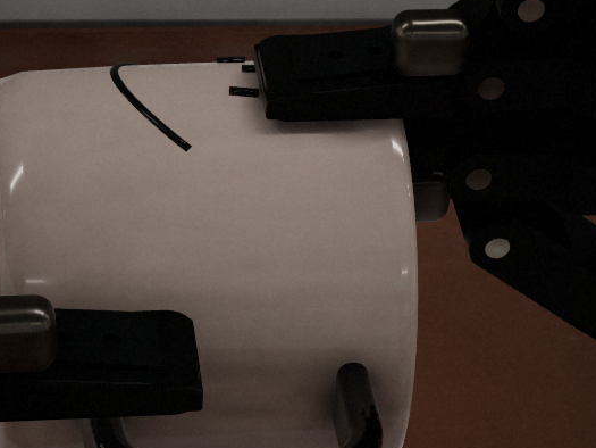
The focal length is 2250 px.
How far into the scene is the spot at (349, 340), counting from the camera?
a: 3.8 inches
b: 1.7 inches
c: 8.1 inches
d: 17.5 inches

d

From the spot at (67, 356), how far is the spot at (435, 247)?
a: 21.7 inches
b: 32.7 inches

a

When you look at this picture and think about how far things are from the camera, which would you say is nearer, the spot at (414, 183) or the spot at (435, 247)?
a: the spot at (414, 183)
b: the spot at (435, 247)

a

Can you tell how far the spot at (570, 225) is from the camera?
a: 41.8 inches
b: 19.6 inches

b

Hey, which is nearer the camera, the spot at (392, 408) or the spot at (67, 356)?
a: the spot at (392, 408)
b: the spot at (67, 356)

b

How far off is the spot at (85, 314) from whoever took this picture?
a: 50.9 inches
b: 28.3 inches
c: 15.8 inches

c

